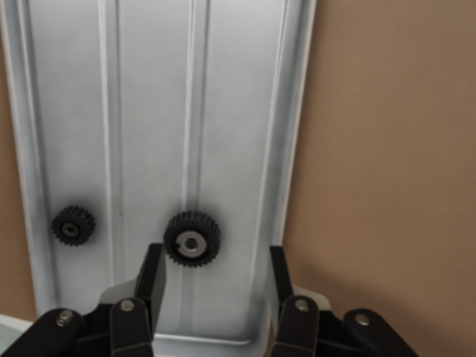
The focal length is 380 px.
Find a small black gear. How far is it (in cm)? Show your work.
Pixel: (79, 220)
Opposite edges: (61, 242), (85, 209)
Span in pixels = sqrt((85 - 61)^2 + (242 - 209)^2) = 41 px
True span ≈ 2.3 cm
Depth = focal length * true span / span in pixels = 380 * 2.3 / 41 = 21.3 cm
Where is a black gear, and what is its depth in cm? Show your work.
Pixel: (202, 254)
Opposite edges: (163, 239), (220, 239)
Span in pixels = 220 - 163 = 57 px
True span ≈ 3.2 cm
Depth = focal length * true span / span in pixels = 380 * 3.2 / 57 = 21.3 cm
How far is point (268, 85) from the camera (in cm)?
18.9
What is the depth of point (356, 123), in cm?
19.7
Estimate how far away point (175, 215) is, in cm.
21.9
